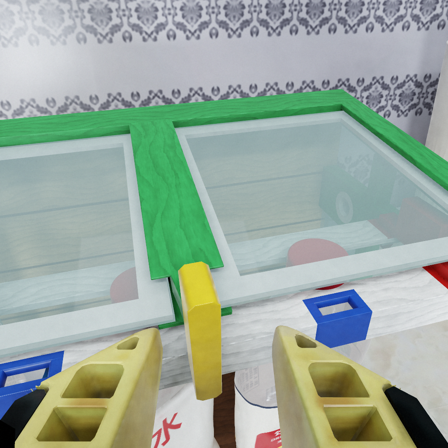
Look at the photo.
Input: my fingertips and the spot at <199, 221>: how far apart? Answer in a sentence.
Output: I estimate 5 cm.
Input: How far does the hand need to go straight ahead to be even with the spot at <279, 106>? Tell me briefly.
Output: Close to 17 cm.
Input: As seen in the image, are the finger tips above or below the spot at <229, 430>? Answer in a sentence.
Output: In the image, the finger tips are above the spot at <229, 430>.
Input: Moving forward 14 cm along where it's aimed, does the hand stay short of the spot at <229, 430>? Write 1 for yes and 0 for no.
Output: 0
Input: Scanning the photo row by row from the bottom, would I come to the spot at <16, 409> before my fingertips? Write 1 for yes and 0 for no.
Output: 1.
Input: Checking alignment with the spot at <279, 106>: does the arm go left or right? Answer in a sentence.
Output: That's right.
